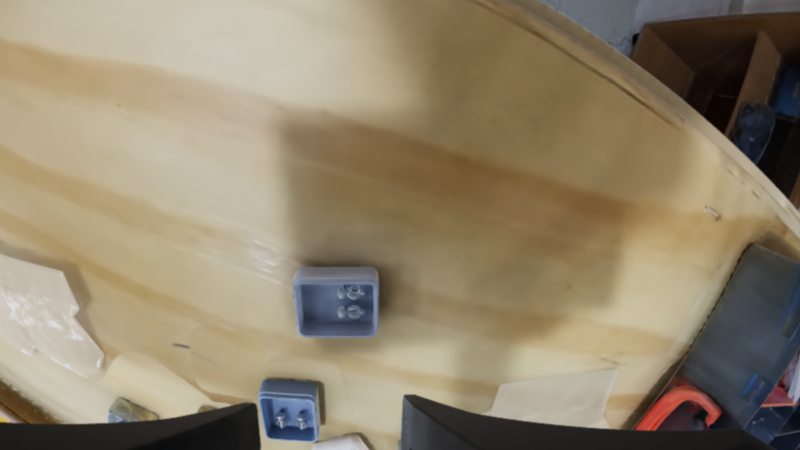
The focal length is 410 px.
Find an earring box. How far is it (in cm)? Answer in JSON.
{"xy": [325, 294], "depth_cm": 12.3}
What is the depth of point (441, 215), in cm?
11.9
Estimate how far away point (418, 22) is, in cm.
10.7
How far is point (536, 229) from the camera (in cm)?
12.0
